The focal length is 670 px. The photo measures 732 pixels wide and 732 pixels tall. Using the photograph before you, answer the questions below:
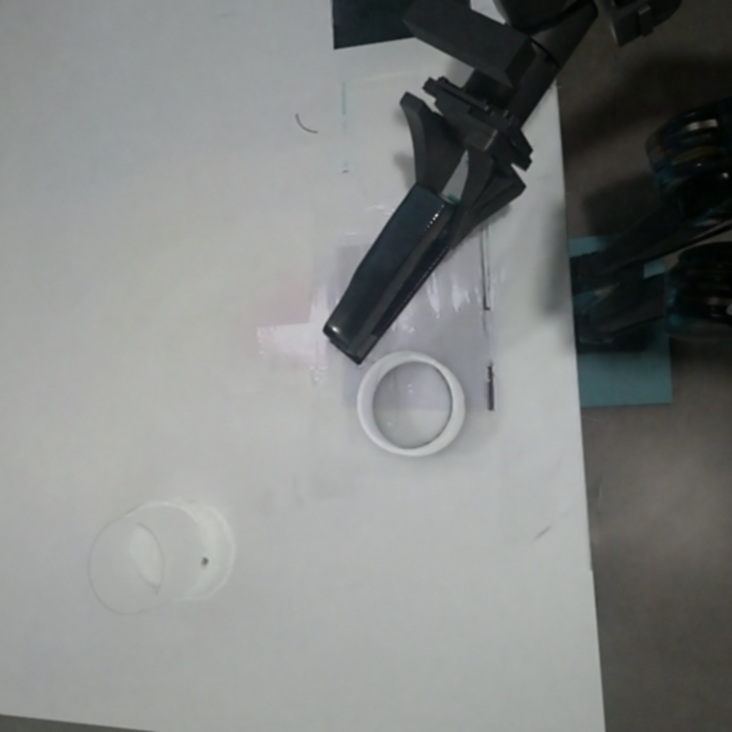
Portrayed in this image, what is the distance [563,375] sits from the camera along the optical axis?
60.9 centimetres

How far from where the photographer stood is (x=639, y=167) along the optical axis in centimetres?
134.6

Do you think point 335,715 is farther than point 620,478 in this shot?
No

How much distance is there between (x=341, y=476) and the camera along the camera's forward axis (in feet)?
2.166

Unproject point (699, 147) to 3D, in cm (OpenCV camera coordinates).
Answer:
(39.6, -26.0, 79.3)

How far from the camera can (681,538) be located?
121.8 centimetres

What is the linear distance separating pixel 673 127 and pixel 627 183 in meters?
0.564

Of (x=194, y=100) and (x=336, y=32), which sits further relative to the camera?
(x=194, y=100)

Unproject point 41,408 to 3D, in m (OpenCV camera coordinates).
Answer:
(-0.384, 0.050, 0.790)

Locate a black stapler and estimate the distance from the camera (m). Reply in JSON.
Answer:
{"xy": [400, 240], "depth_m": 0.543}

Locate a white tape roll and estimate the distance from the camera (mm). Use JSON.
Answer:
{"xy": [365, 417], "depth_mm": 633}

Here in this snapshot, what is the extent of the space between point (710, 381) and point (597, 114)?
1.945 ft

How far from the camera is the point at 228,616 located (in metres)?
0.675

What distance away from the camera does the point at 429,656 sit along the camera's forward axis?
0.607 m

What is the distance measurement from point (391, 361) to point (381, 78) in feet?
1.029

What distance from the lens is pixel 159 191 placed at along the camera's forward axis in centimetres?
78.5

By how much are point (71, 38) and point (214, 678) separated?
2.621ft

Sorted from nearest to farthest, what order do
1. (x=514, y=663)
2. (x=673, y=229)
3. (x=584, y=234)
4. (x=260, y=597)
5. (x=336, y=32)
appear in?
(x=514, y=663) < (x=260, y=597) < (x=336, y=32) < (x=673, y=229) < (x=584, y=234)

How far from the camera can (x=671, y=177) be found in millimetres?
814
